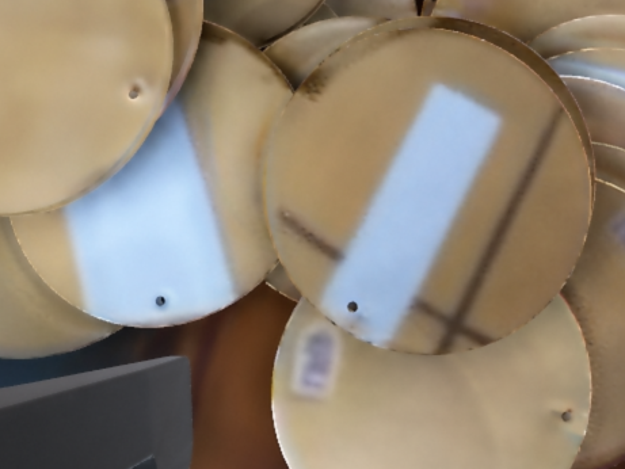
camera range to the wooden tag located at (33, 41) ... 4.6 inches
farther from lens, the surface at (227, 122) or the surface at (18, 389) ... the surface at (227, 122)
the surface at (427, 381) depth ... 4.6 inches
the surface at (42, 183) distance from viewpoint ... 4.5 inches
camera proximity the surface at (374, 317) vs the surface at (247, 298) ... the surface at (374, 317)
